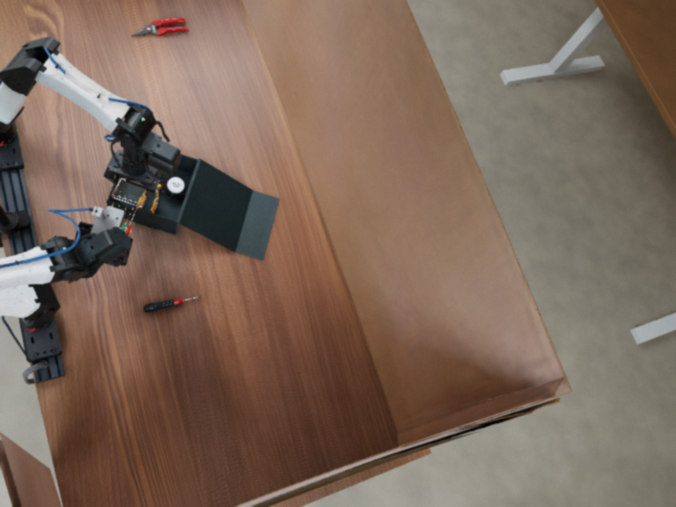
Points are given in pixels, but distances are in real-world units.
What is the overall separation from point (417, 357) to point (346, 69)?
0.69 m

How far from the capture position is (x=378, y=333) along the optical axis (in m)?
1.67

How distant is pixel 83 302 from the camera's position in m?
1.59

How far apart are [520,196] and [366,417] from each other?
5.645 ft

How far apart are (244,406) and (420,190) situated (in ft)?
2.28

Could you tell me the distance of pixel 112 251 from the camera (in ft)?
4.44

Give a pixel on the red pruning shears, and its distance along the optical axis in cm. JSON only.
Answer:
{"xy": [150, 26], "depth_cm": 193.9}

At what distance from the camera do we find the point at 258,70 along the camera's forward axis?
199.6 cm

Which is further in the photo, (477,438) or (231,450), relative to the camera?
(477,438)

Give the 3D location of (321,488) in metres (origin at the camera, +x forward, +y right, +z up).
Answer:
(1.573, -0.039, -0.566)

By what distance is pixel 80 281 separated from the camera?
1606mm

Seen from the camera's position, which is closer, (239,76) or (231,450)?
(231,450)

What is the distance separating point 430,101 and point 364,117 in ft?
0.95

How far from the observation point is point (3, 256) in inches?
90.56

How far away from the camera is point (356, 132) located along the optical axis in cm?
154.7

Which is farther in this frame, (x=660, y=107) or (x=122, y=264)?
(x=660, y=107)

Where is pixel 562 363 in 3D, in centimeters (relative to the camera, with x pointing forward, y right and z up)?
(275.6, 95.2, -46.7)

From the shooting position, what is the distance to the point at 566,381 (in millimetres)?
989
